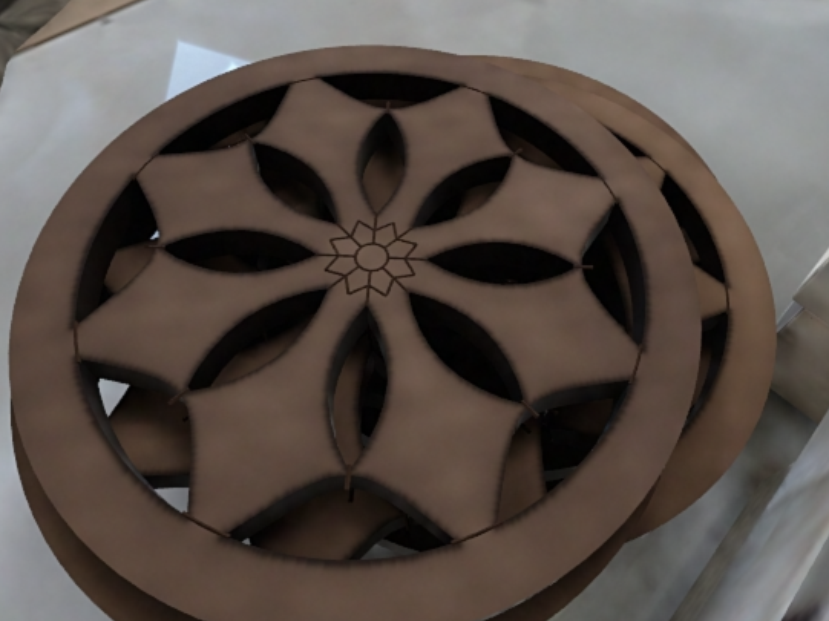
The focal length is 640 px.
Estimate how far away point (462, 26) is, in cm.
28.1
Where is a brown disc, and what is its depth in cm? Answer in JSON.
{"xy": [446, 469], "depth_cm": 10.9}
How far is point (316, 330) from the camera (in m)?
0.122
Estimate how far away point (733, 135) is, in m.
0.252
